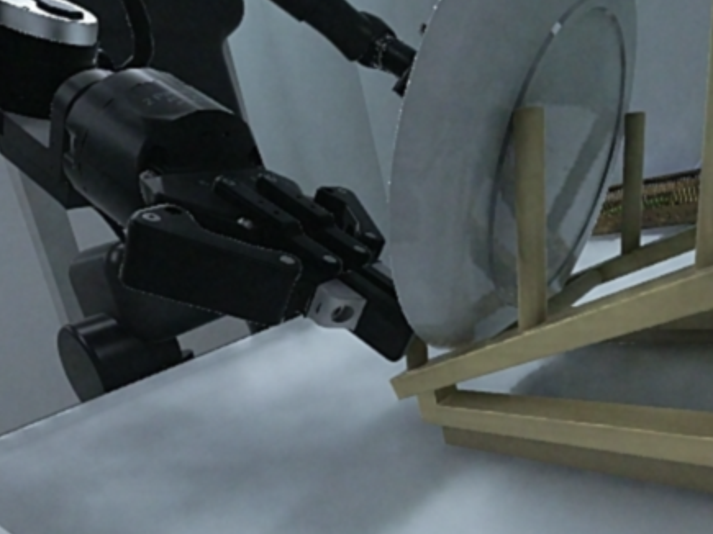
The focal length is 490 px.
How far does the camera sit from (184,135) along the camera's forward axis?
21.9 cm

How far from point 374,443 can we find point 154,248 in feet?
0.390

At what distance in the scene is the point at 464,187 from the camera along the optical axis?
14.1 centimetres

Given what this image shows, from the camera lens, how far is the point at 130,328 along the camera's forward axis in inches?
23.08

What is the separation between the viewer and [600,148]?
0.218m

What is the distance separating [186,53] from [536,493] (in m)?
0.653

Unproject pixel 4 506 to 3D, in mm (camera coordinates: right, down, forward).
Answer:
(-162, 114, 253)

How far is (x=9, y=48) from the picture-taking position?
0.883ft

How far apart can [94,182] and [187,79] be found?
1.524 feet

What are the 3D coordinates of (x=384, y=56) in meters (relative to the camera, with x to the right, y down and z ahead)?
(0.064, -0.373, 0.868)

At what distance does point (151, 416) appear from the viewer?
334 millimetres

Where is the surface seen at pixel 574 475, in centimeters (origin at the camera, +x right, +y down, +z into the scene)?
(7.4, 6.8, 15.0)

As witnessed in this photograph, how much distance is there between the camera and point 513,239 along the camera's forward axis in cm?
17.7

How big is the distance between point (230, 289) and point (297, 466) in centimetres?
8.5

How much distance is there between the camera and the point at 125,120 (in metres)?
0.219

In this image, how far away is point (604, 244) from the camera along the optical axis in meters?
0.548

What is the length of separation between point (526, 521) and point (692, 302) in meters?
0.078
